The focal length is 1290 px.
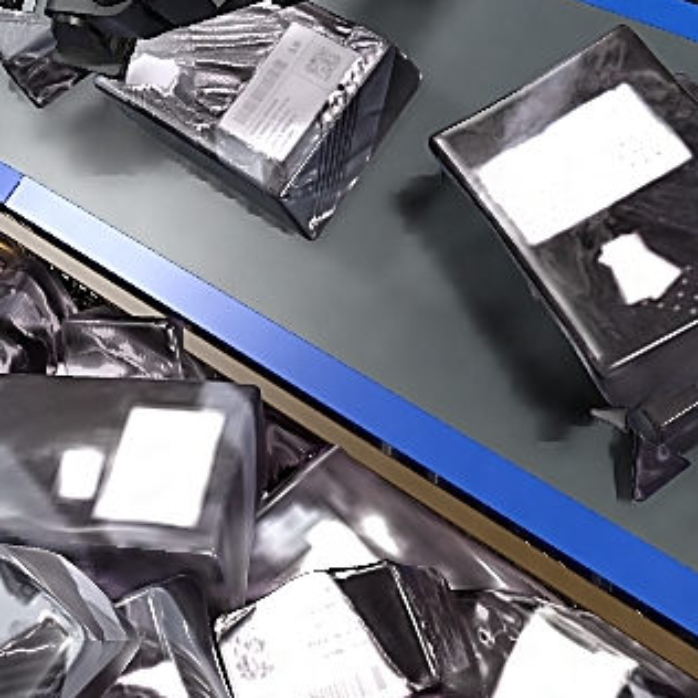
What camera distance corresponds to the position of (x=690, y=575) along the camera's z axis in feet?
4.129

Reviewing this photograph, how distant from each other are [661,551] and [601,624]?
0.093 m

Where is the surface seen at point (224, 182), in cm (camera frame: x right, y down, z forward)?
(-14.9, -20.0, 153.4)

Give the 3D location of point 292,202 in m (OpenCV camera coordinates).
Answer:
(-0.061, -0.161, 1.406)

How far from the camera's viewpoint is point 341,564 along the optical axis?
4.550ft

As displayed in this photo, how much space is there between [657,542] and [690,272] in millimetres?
297

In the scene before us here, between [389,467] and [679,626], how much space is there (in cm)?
32.2

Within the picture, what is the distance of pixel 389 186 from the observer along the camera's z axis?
148.9cm

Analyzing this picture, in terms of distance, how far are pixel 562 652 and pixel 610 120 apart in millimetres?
498

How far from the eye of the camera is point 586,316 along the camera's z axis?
1.117 metres

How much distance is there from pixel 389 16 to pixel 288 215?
0.320m

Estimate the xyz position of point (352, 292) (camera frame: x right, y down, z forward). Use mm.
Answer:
(3, -64, 1457)

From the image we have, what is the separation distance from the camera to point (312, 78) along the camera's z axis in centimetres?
142.5

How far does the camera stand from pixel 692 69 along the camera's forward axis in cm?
143.1

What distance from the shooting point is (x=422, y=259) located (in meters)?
1.446

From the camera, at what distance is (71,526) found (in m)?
1.290

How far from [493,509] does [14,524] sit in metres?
0.477

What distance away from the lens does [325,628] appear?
1.231m
